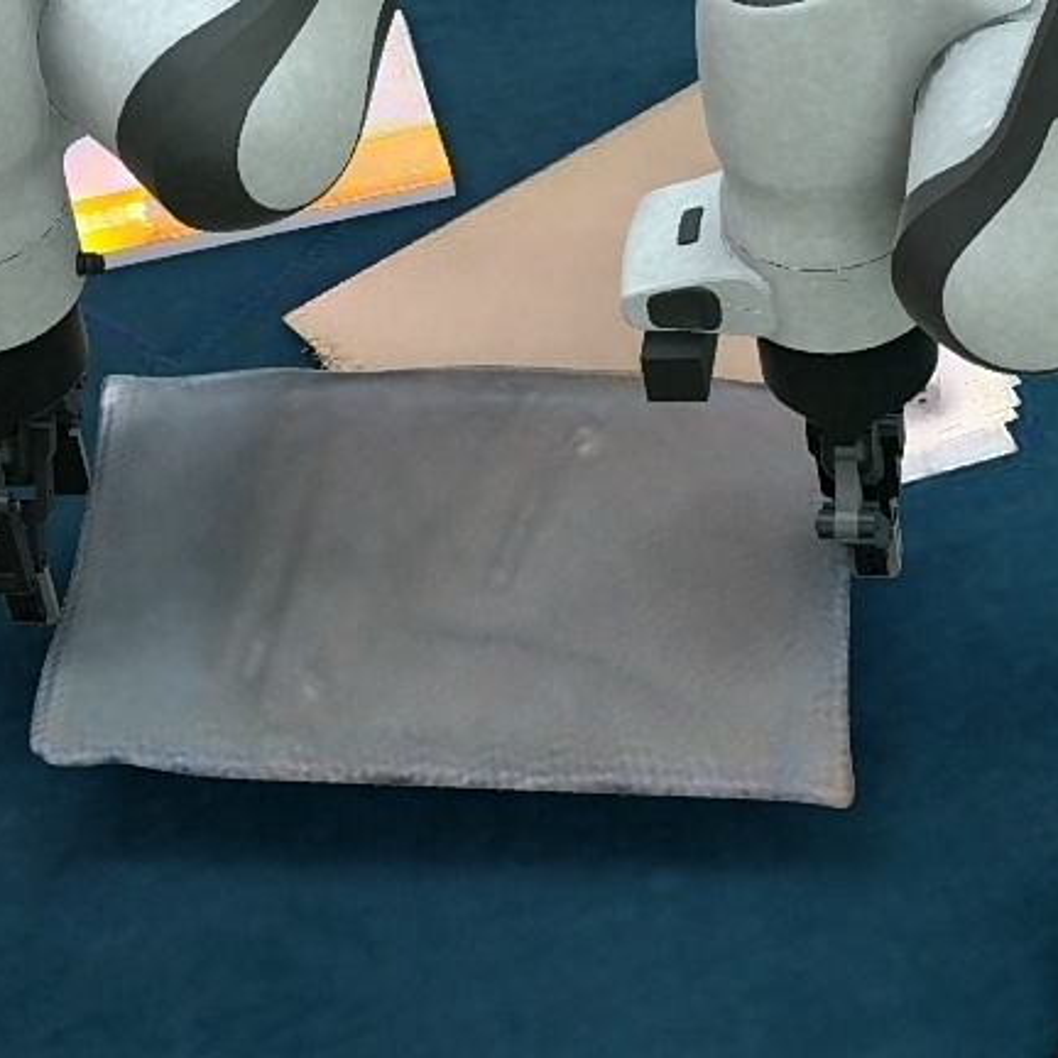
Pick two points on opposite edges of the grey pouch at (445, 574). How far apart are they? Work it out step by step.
Physical span ≈ 34.6 cm
Endpoints: (76, 557), (849, 594)
Span in pixels = √((849 - 76)² + (594 - 557)²) = 774 px
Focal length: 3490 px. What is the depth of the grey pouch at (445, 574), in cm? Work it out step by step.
Depth = focal length × physical span / span in pixels = 3490 × 34.6 / 774 = 156.0 cm
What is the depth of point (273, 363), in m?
1.721
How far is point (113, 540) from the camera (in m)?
1.566
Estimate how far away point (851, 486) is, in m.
1.451
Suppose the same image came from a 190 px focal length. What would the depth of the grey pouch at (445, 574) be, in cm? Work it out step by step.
Depth = focal length × physical span / span in pixels = 190 × 34.6 / 774 = 8.5 cm
